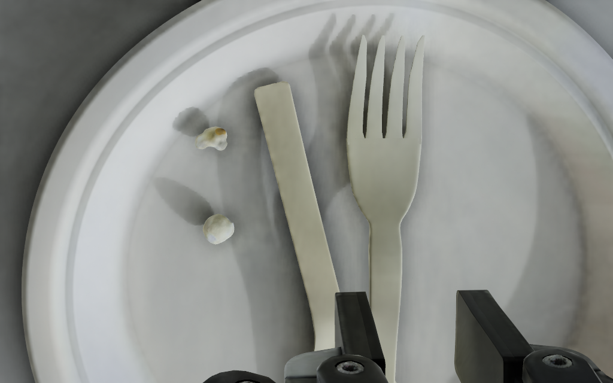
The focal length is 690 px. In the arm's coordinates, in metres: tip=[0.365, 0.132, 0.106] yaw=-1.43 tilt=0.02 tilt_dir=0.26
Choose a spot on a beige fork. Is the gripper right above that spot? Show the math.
Beige fork: pixel (379, 201)
Going straight down, the gripper lands at: (377, 255)
Gap right in the image ≈ 0.001 m
Gap up in the image ≈ 0.017 m
Image right, in the arm's axes = (cos(yaw), sin(yaw)) = (cos(-1.43), sin(-1.43)) = (0.140, -0.990)
Image up, in the arm's axes = (-sin(yaw), cos(yaw)) = (0.990, 0.140)
Move = gap right × image right + gap up × image up = 0.001 × (0.140, -0.990) + 0.017 × (0.990, 0.140) = (0.017, 0.001) m
Goal = tip + move = (0.365, 0.132) + (0.017, 0.001) = (0.382, 0.133) m
Length of the move = √(0.017² + 0.001²) = 0.017 m
Lined up (within 0.02 m)? 0.017 < 0.02, so yes
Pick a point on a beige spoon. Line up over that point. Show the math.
Beige spoon: pixel (285, 166)
Going straight down, the gripper lands at: (377, 255)
Gap right in the image ≈ -0.030 m
Gap up in the image ≈ 0.030 m
Image right, in the arm's axes = (cos(yaw), sin(yaw)) = (cos(-1.43), sin(-1.43)) = (0.140, -0.990)
Image up, in the arm's axes = (-sin(yaw), cos(yaw)) = (0.990, 0.140)
Move = gap right × image right + gap up × image up = -0.030 × (0.140, -0.990) + 0.030 × (0.990, 0.140) = (0.025, 0.034) m
Goal = tip + move = (0.365, 0.132) + (0.025, 0.034) = (0.390, 0.166) m
Length of the move = √(0.025² + 0.034²) = 0.042 m
Already lined up (within 0.02 m)? 0.042 ≥ 0.02, so no
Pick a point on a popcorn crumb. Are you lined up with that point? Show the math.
Popcorn crumb: pixel (209, 137)
Going straight down, the gripper lands at: (377, 255)
Gap right in the image ≈ -0.055 m
Gap up in the image ≈ 0.039 m
Image right, in the arm's axes = (cos(yaw), sin(yaw)) = (cos(-1.43), sin(-1.43)) = (0.140, -0.990)
Image up, in the arm's axes = (-sin(yaw), cos(yaw)) = (0.990, 0.140)
Move = gap right × image right + gap up × image up = -0.055 × (0.140, -0.990) + 0.039 × (0.990, 0.140) = (0.031, 0.060) m
Goal = tip + move = (0.365, 0.132) + (0.031, 0.060) = (0.396, 0.192) m
Length of the move = √(0.031² + 0.060²) = 0.068 m
Lined up (within 0.02 m)? 0.068 ≥ 0.02, so no
